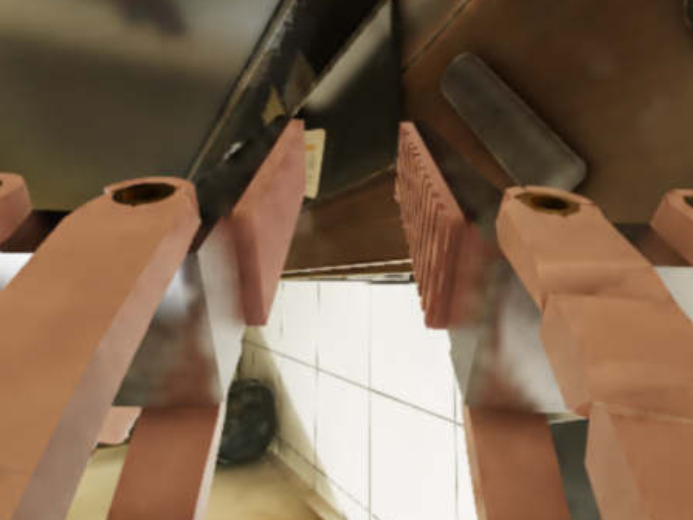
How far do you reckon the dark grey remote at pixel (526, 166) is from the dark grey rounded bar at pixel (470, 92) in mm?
They're about 76 millimeters apart.
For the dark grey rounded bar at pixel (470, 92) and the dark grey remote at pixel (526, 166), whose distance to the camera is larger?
Probably the dark grey rounded bar.
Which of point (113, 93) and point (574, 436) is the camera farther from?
Point (574, 436), I'd say.
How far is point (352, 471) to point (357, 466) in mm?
roughly 44 millimeters
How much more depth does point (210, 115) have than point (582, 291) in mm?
Approximately 449 millimeters.
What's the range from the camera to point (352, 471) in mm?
The depth is 1663 millimeters.
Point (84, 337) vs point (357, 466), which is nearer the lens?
Point (84, 337).
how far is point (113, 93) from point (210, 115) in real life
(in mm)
The distance is about 100 millimeters.
